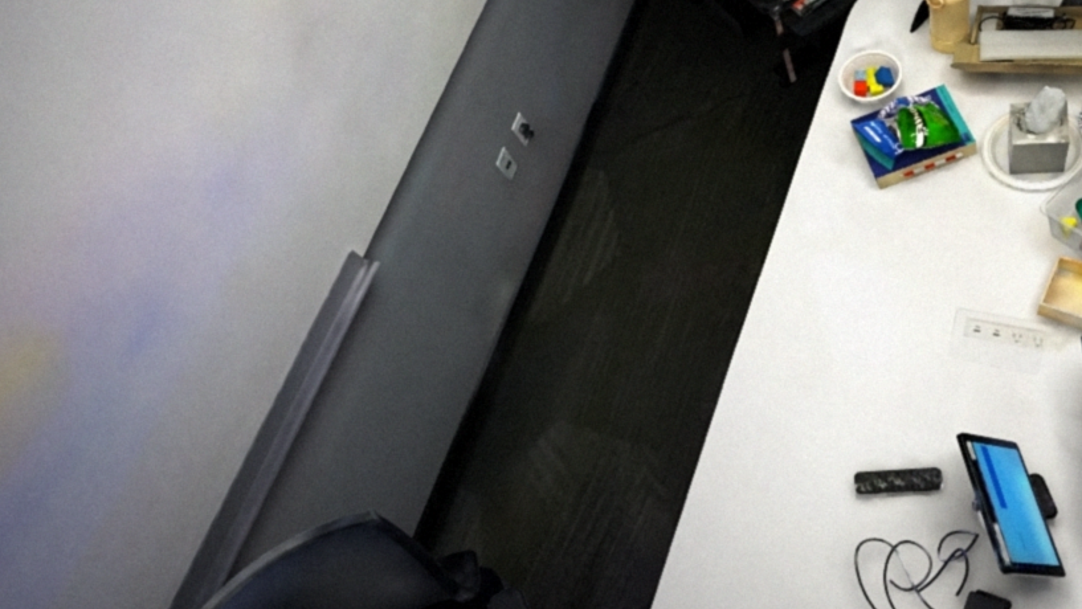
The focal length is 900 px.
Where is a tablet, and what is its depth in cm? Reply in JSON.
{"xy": [999, 505], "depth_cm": 163.2}
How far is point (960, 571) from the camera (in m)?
1.748
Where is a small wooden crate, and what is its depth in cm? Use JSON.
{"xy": [1081, 307], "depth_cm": 188.8}
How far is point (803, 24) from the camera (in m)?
2.489
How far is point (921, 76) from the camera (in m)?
2.285
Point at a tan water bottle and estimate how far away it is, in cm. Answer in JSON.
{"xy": [944, 27], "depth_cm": 220.0}
